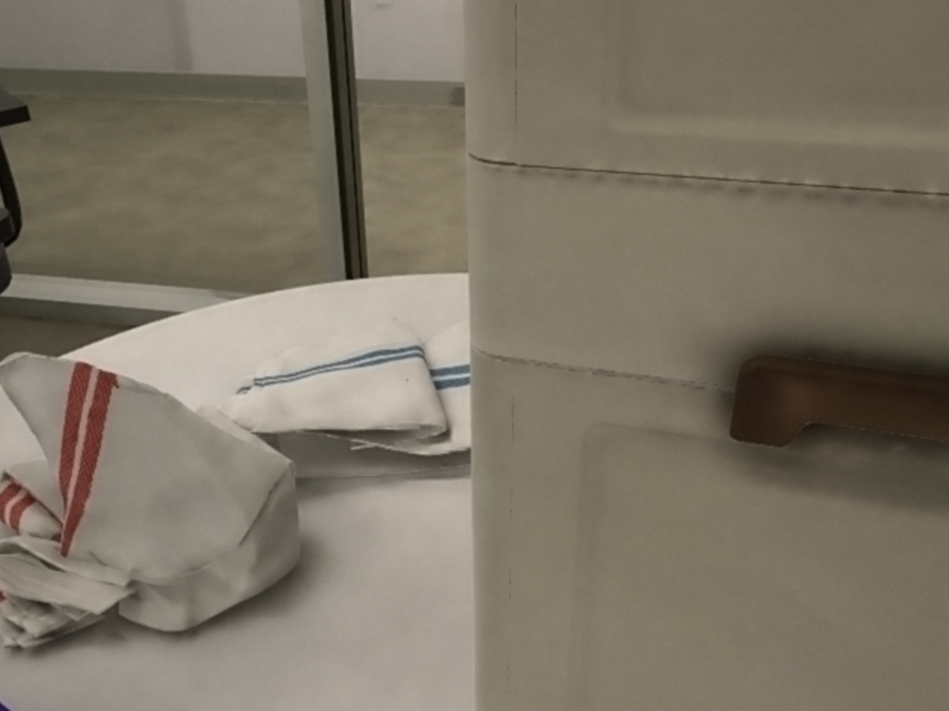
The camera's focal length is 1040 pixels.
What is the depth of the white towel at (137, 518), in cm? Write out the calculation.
Real span ≈ 14.2 cm
Edge pixels: (136, 381), (138, 623)
Span in the image = sqrt((138 - 136)^2 + (623 - 381)^2) = 242 px
Depth = focal length * real span / span in the image = 1040 * 14.2 / 242 = 61.0 cm
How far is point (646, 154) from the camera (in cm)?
27.6
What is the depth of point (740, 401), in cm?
29.6
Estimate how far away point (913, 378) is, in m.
0.276
